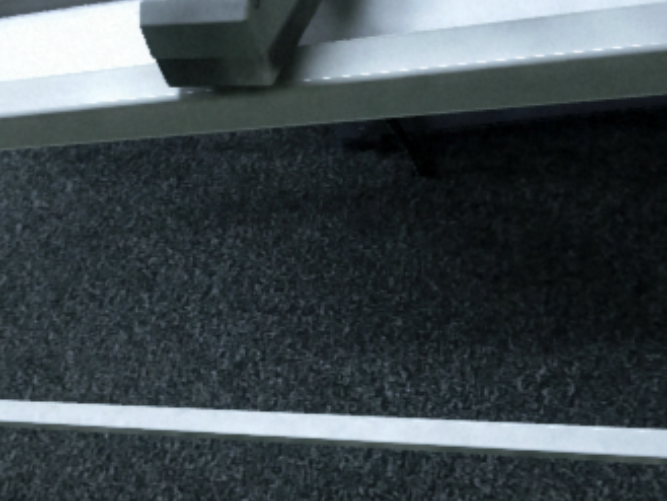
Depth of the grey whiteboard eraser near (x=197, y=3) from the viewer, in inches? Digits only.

15.1

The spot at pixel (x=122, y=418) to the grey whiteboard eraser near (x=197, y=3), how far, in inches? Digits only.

24.1

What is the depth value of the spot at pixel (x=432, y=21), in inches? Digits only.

17.1

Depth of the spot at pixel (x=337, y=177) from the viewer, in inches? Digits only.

49.4

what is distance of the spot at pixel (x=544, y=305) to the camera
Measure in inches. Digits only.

42.2

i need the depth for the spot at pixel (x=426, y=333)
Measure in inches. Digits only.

43.2

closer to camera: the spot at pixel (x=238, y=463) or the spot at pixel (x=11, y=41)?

spot at pixel (x=11, y=41)

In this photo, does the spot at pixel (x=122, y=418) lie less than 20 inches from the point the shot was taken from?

No.

